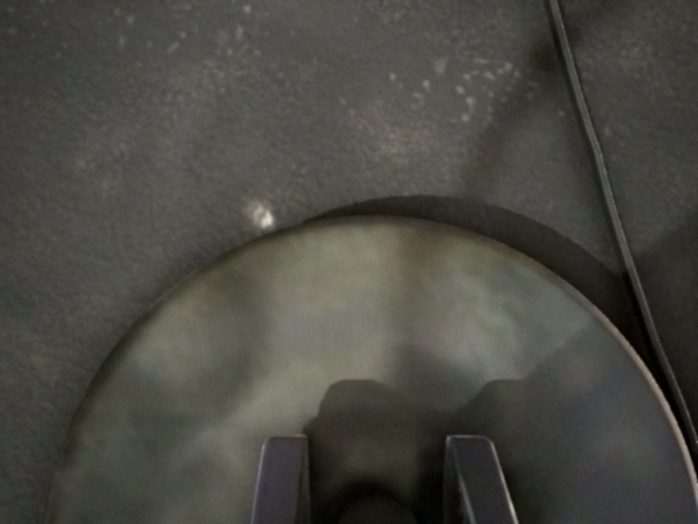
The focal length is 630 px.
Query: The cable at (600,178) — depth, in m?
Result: It's 0.149 m away.
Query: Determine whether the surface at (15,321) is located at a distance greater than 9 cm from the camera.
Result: Yes
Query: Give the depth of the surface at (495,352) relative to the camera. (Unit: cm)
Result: Looks like 12.0 cm.
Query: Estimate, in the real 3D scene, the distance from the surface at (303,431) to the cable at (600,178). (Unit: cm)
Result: 9.0 cm
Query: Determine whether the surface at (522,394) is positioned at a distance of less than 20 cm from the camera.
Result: Yes
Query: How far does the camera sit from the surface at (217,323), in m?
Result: Approximately 0.120 m.
